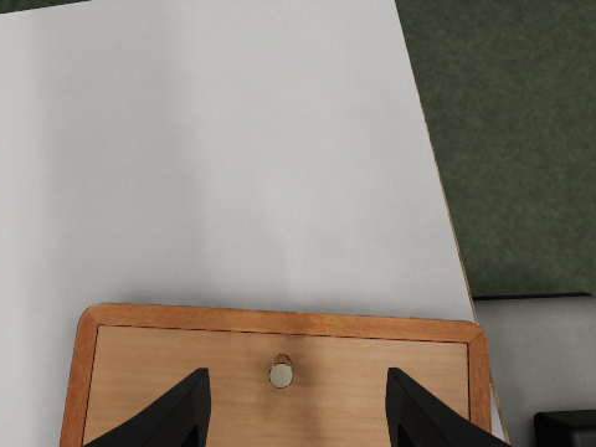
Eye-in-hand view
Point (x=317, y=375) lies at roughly 171 mm from the camera.
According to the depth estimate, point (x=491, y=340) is 616 mm from the camera.
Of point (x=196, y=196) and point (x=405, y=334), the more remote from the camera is point (x=196, y=196).
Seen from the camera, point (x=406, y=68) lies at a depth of 220 mm.
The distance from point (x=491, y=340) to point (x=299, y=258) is 528 mm.
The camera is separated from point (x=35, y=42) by 218 mm.
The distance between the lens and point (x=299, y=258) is 200 mm.
